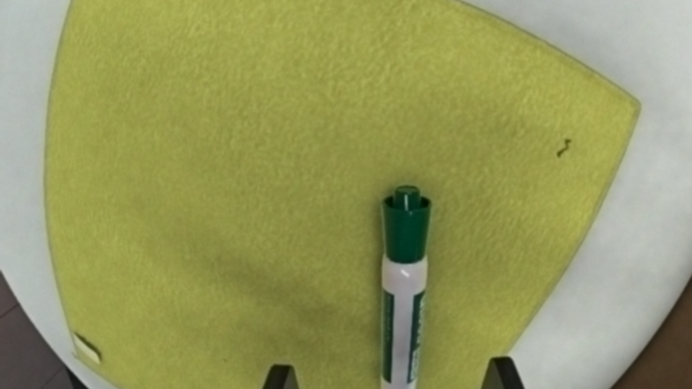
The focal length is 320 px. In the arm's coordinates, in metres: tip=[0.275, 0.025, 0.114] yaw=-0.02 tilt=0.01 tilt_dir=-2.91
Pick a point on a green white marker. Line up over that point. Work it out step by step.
Green white marker: at (404, 323)
Where the gripper would land: (388, 302)
Offset right in the image ≈ 0.007 m
Offset up in the image ≈ -0.010 m
Image right, in the arm's axes = (cos(yaw), sin(yaw)) = (cos(-0.02), sin(-0.02)) = (1.000, -0.020)
Image up, in the arm's axes = (-sin(yaw), cos(yaw)) = (0.020, 1.000)
Move = offset right × image right + offset up × image up = 0.007 × (1.000, -0.020) + (-0.010) × (0.020, 1.000) = (0.007, -0.010) m
Goal = tip + move = (0.275, 0.025) + (0.007, -0.010) = (0.282, 0.015) m
Length of the move = √(0.007² + (-0.010)²) = 0.012 m
Lined up already (within 0.02 m)? 0.012 < 0.02, so yes
